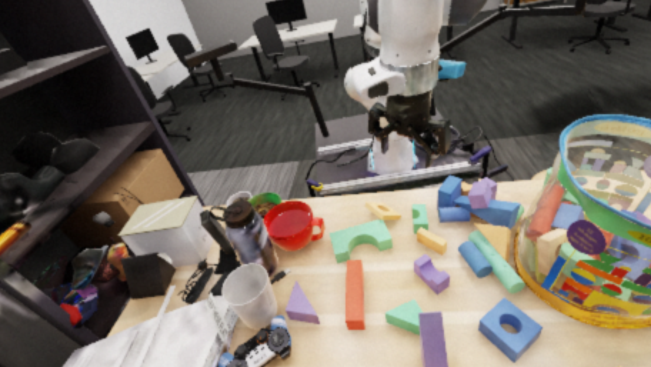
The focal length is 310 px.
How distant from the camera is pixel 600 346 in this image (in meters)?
0.582

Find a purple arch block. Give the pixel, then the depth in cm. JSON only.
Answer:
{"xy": [426, 273], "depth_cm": 73.4}

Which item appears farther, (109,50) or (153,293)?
(109,50)

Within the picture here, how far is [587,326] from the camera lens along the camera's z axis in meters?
0.609

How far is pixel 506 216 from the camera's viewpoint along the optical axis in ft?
2.398

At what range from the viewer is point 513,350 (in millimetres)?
571

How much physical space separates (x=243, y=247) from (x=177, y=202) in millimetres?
292

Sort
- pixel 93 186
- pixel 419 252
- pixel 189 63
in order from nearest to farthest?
1. pixel 419 252
2. pixel 189 63
3. pixel 93 186

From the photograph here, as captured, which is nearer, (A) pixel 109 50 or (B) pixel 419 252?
(B) pixel 419 252

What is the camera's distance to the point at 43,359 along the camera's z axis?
0.982 meters

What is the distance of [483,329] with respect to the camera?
24.51 inches

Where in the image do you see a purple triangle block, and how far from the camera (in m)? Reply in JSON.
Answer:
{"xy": [303, 310], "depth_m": 0.704}

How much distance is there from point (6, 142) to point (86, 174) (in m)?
0.416

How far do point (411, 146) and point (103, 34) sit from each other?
51.34 inches

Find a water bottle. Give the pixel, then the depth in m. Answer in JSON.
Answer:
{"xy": [244, 240], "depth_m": 0.735}

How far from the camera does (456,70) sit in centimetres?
49.3

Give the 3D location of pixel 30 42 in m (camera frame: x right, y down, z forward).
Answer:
(-1.238, -0.601, 1.294)

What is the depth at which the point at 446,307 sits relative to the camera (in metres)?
0.688

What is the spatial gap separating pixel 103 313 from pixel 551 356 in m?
1.427

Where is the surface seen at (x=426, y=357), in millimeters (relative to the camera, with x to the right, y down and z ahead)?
(171, 291, 552)
